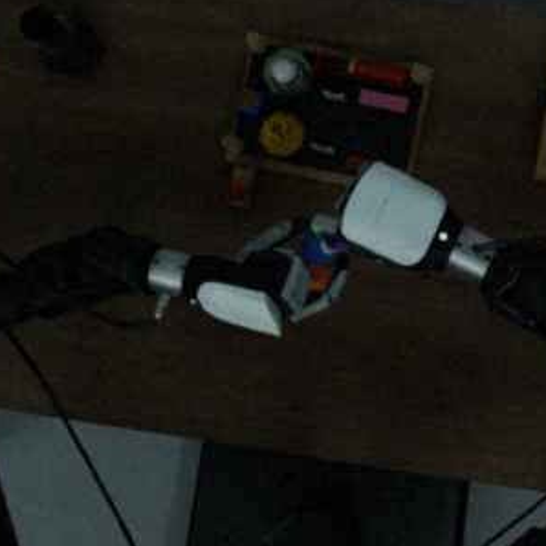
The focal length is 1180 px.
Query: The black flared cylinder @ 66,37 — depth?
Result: The black flared cylinder @ 66,37 has a depth from the camera of 1.47 m.
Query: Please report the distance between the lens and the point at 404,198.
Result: The distance between the lens and the point at 404,198 is 1.14 m.
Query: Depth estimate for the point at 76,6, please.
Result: The point at 76,6 has a depth from the camera of 1.56 m.
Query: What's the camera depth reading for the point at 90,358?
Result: From where the picture was taken, the point at 90,358 is about 1.53 m away.
